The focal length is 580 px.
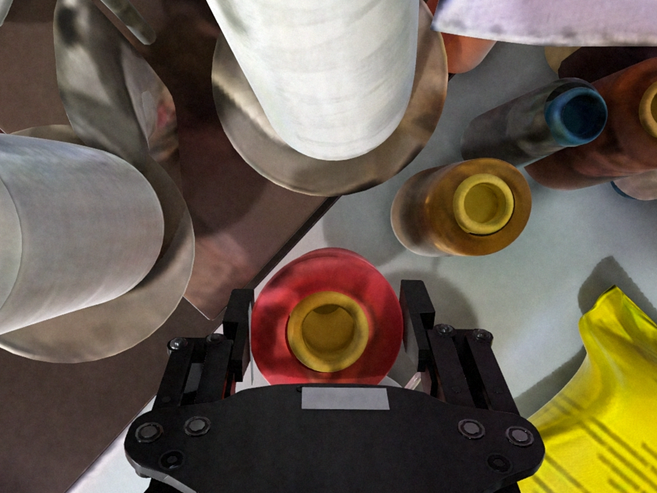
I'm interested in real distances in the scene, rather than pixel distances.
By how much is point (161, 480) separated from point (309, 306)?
69mm

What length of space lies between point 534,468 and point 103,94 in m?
0.218

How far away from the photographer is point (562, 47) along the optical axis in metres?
0.322

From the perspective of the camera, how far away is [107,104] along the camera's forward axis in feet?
0.807

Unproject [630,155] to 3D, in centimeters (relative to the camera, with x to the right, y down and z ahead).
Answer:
(12.4, -3.8, 24.2)

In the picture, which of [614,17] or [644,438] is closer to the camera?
[614,17]

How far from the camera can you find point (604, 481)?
0.991ft

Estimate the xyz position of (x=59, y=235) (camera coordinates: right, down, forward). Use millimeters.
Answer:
(-73, -3, 158)

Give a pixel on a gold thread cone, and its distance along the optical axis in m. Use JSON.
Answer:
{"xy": [426, 212], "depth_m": 0.250}

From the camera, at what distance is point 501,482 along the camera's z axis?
0.388 ft

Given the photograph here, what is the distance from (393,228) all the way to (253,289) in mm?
150

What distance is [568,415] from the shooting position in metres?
0.312

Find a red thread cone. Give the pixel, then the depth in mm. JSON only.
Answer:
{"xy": [334, 288], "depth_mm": 174}

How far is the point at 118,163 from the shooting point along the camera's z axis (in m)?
0.223

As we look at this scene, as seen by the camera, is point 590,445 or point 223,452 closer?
point 223,452

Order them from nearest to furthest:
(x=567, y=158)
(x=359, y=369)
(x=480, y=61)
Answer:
(x=359, y=369) → (x=567, y=158) → (x=480, y=61)

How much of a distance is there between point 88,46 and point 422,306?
7.41 inches

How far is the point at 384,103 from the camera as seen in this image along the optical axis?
0.190m

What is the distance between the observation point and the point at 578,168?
28.3 centimetres
